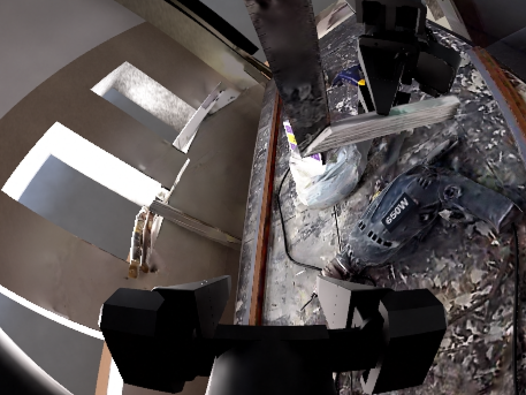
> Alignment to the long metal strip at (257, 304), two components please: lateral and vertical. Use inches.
left: 1.4, down: 7.7
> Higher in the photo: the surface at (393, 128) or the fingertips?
the surface at (393, 128)
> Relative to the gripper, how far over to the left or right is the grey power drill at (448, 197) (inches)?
right: 8.9
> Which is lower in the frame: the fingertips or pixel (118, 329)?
pixel (118, 329)
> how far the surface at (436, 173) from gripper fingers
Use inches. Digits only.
10.7
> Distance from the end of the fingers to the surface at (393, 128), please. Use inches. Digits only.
6.7
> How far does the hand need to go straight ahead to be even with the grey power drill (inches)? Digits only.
3.8
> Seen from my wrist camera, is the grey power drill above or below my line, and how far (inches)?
up: 2.2
